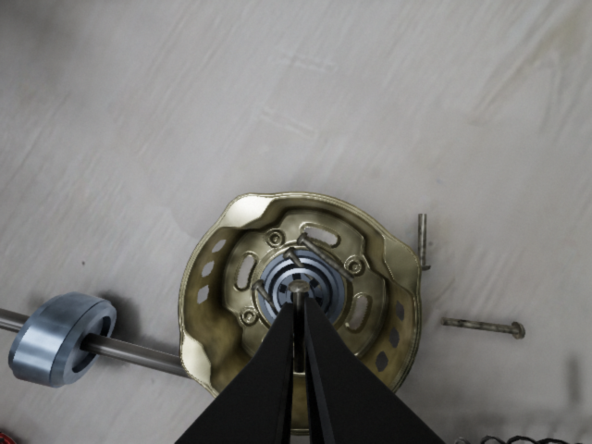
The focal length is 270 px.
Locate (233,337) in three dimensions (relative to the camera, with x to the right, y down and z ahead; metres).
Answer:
(-0.030, 0.055, 0.130)

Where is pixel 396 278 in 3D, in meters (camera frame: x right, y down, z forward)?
(0.037, 0.021, 0.099)

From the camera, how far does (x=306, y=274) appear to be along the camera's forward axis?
128mm

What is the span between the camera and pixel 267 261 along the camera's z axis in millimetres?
135

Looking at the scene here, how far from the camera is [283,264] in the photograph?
13.0 centimetres

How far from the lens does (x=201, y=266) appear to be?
11.3 centimetres

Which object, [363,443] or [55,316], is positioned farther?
[55,316]

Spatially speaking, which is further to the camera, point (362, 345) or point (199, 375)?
point (362, 345)

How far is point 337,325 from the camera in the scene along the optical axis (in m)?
0.132

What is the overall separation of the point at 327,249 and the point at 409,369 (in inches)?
2.33

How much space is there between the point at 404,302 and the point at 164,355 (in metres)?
0.113

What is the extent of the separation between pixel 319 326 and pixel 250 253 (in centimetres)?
7.5

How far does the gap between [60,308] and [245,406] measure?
11.6 centimetres

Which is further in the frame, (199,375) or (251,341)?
(251,341)

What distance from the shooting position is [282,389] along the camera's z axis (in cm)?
4.9

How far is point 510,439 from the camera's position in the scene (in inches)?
4.55

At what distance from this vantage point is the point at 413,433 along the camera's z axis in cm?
3.6
